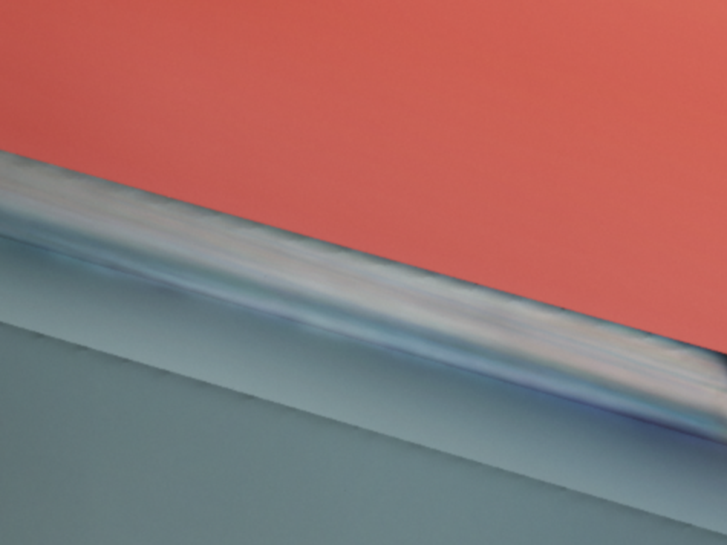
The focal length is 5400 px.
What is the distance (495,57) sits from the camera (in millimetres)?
2638

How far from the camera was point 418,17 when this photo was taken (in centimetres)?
264.4

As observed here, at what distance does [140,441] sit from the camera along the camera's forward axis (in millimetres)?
2824

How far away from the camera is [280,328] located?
108.48 inches

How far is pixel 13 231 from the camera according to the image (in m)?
2.814

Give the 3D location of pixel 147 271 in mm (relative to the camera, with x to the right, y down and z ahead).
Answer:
(-111, 0, 2787)

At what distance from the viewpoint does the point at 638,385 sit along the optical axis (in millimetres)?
2710

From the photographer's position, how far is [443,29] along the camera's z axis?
104.02 inches

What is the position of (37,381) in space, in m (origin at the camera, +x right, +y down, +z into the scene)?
(-0.171, 0.057, 2.832)

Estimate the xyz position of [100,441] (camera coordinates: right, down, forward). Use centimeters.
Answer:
(-13.8, 8.9, 283.8)

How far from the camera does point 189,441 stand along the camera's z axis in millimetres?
2808

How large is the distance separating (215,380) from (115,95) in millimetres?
155

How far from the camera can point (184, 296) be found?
2774 mm
